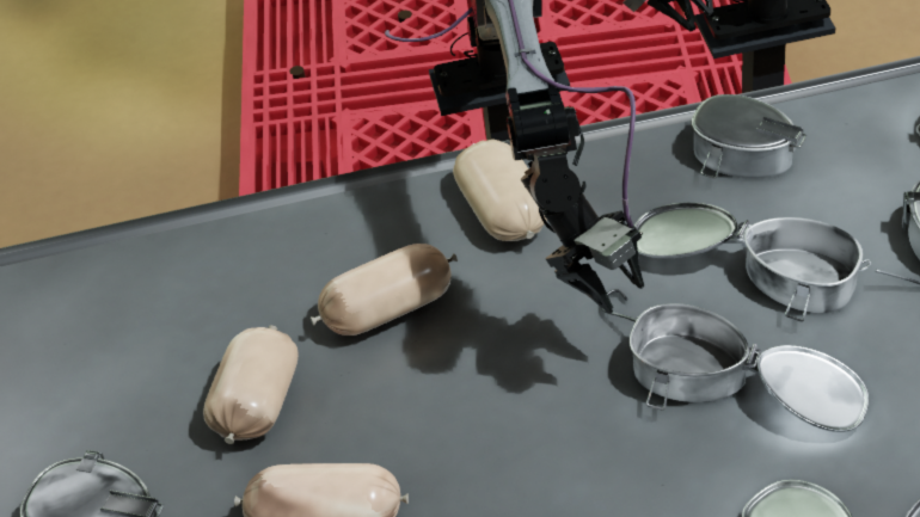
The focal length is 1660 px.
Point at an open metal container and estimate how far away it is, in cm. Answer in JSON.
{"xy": [685, 356], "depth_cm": 224.1}
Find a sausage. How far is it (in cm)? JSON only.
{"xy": [231, 402], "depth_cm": 212.6}
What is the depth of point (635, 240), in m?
2.057
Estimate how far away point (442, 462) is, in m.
2.133
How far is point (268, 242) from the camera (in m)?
2.433
